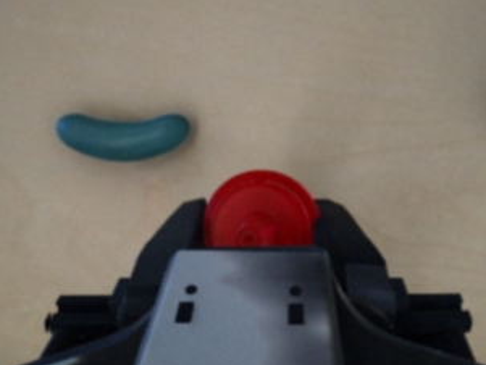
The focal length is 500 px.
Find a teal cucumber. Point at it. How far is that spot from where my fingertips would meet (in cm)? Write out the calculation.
Where the fingertips would meet: pixel (264, 230), depth ≈ 16.1 cm
Teal cucumber: pixel (73, 125), depth ≈ 26.4 cm
Ahead = object depth − fingertip depth = 26.4 − 16.1 = 10.3 cm
Right of the fingertips ≈ -10.3 cm
Down from the fingertips ≈ -4.7 cm
Total distance = √(ahead² + right² + down²) = √(10.3² + (-10.3)² + (-4.7)²) = 15.3 cm
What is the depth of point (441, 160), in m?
0.287
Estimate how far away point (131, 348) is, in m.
0.097
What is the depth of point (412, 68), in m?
0.285
